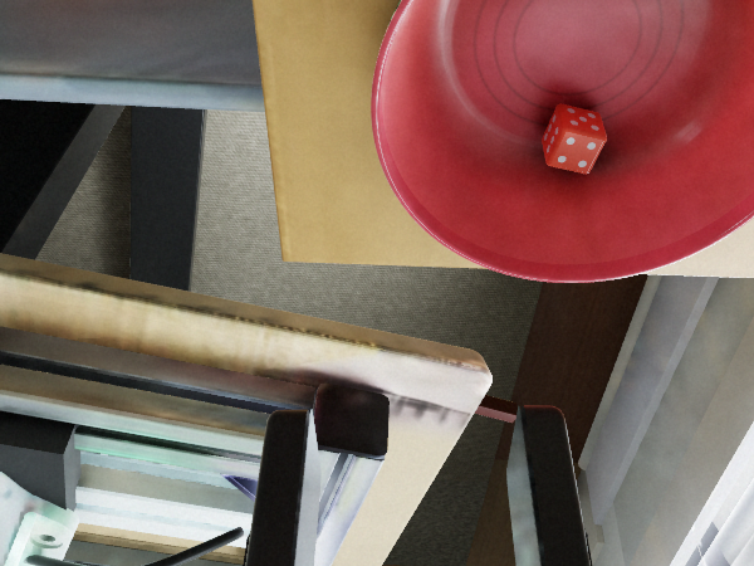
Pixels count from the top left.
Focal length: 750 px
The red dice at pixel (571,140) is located 14 centimetres from the end effector's fingertips.
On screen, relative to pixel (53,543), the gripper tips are higher.
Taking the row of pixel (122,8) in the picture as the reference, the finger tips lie below it.
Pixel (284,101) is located 16 centimetres from the end effector's fingertips.
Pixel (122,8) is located 34 centimetres from the end effector's fingertips.
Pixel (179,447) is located 29 centimetres from the end effector's fingertips.
